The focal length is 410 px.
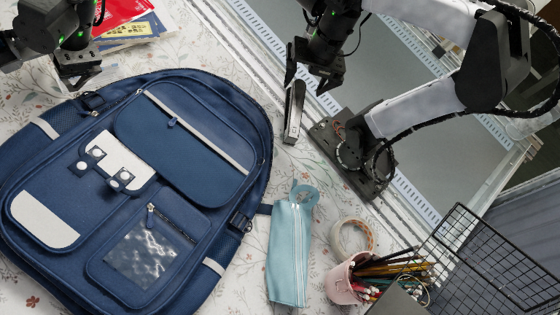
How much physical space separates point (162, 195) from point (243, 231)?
15.0 cm

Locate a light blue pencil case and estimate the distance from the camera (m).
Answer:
(284, 265), 0.711 m

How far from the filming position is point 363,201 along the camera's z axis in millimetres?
868

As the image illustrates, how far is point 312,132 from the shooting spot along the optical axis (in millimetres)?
878

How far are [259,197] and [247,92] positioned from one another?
247 mm

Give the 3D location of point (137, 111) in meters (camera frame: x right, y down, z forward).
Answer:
(-0.249, -0.081, 0.725)

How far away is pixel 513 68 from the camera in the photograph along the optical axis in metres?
0.541

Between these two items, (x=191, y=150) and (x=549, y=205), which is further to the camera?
(x=549, y=205)

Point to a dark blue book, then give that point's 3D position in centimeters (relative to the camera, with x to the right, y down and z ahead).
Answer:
(124, 33), at (-30.1, -23.9, 80.2)

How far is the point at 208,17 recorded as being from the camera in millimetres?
940

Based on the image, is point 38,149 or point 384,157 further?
point 384,157

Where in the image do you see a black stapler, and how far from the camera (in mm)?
(290,110), 853 mm

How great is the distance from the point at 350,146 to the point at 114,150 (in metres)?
0.424

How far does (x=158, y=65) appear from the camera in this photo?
84.1 cm

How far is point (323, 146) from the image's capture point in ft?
2.861

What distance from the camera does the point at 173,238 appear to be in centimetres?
66.8

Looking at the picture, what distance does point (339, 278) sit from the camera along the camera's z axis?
0.697 metres

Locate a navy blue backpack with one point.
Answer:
(82,223)

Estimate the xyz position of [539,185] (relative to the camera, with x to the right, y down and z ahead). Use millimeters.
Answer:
(559, 61, 894)

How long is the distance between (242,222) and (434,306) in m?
0.398
